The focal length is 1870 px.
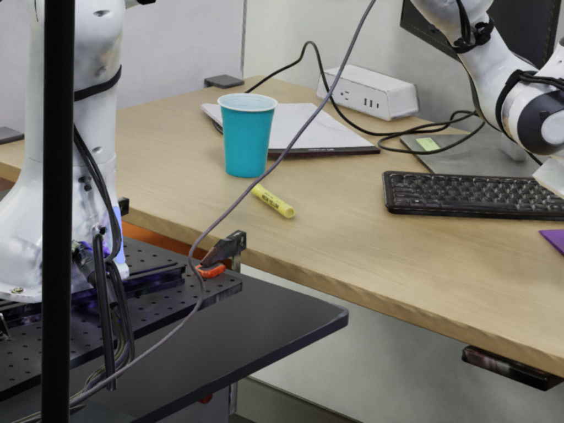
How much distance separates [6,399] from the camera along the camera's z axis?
6.680ft

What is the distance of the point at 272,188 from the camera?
2922mm

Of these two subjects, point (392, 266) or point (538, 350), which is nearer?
point (538, 350)

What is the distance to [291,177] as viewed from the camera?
2982mm

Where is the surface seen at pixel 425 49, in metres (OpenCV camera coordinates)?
(0.261, -0.295, 3.392)

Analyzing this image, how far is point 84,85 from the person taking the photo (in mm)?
2192

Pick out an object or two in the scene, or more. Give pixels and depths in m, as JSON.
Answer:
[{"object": "white power strip", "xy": [357, 90], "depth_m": 3.337}, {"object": "black cable", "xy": [394, 135], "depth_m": 3.215}, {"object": "black keyboard", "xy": [473, 203], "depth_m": 2.842}, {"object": "teal cup", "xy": [258, 117], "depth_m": 2.921}, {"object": "yellow marker", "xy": [266, 194], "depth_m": 2.841}]

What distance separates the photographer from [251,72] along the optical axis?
12.108ft

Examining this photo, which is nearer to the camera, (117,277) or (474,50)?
(117,277)

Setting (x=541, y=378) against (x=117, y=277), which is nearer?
(x=117, y=277)

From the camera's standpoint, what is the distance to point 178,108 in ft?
10.91

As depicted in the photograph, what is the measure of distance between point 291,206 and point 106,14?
79.0 centimetres

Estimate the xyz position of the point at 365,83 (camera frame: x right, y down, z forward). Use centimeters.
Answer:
(15.0, -22.7, 332.5)

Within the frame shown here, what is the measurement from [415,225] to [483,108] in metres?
0.34

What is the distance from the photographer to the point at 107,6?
211.3cm

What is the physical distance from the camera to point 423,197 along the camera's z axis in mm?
2854

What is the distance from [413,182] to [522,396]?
67.9 centimetres

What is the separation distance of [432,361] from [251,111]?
0.84m
